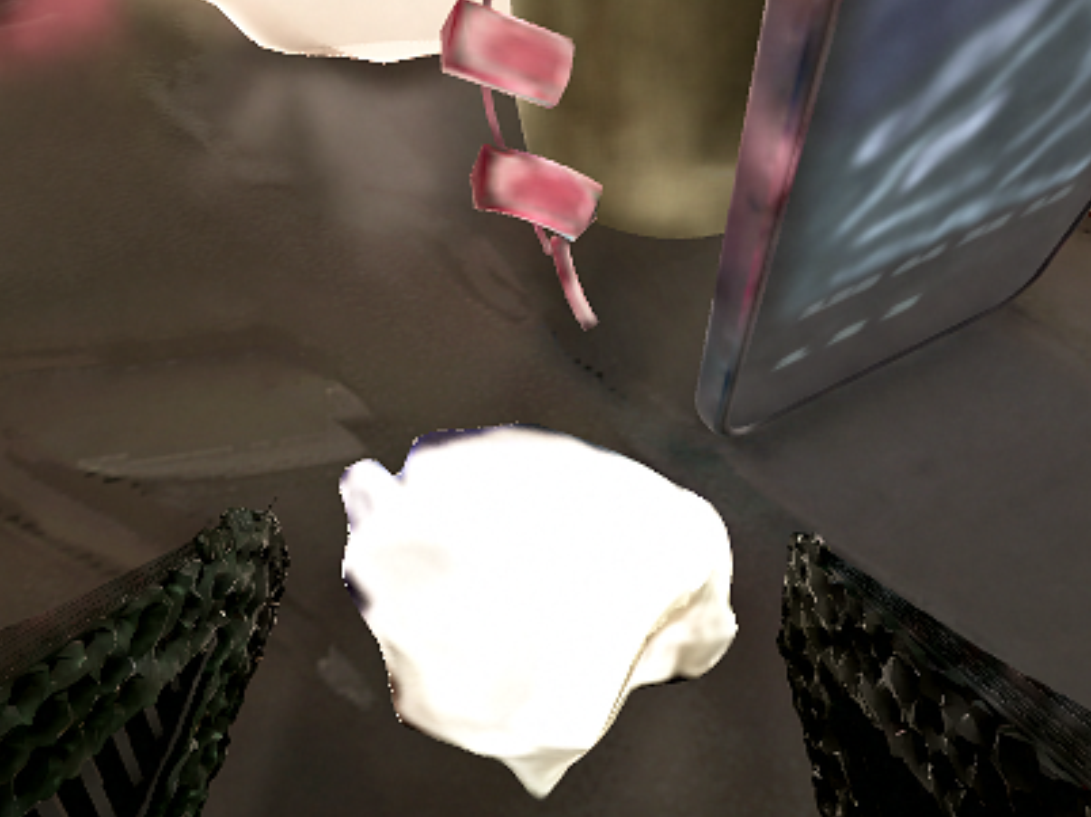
Prompt: For my lab report, what is the width of the crumpled white tissue in mm? Just the number.
Response: 59

Prompt: The crumpled white tissue is how far from the camera in mm? Just the number.
Response: 92

